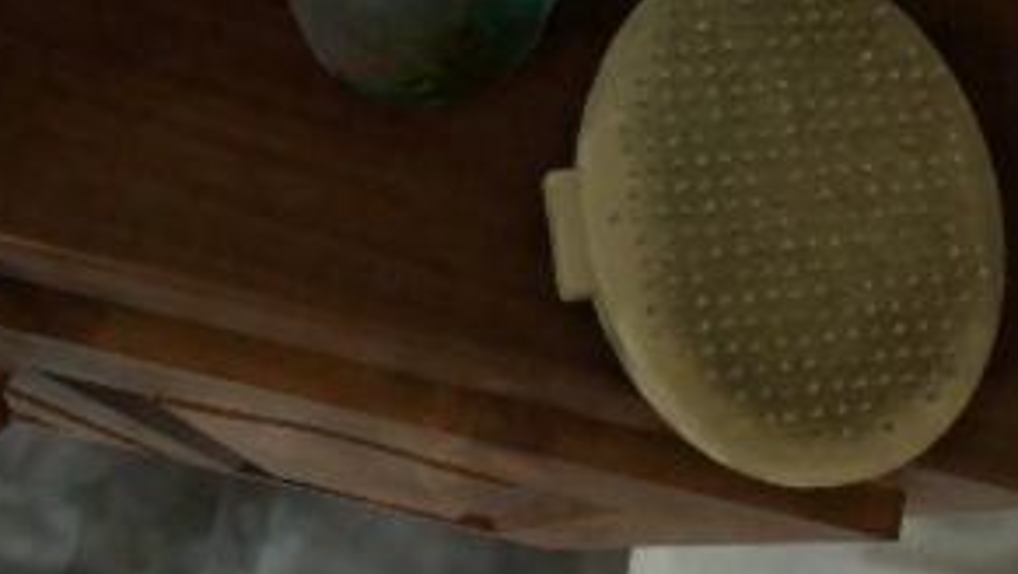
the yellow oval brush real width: 10.6 cm
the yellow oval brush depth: 20.0 cm
